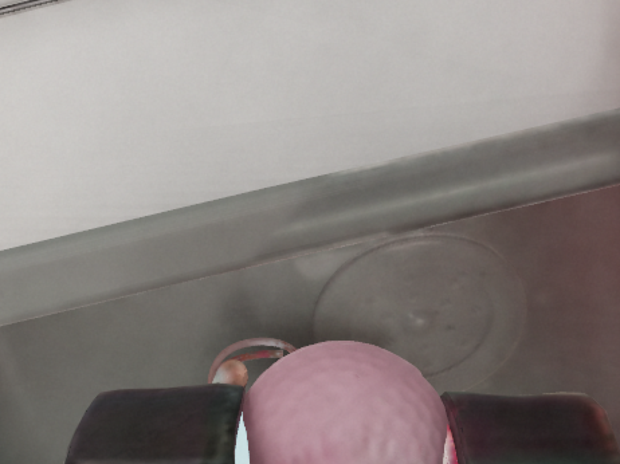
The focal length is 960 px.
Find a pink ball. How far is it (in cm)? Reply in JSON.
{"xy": [337, 437], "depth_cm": 15.7}
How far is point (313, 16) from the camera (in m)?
0.167
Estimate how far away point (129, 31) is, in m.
0.166
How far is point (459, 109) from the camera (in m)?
0.178
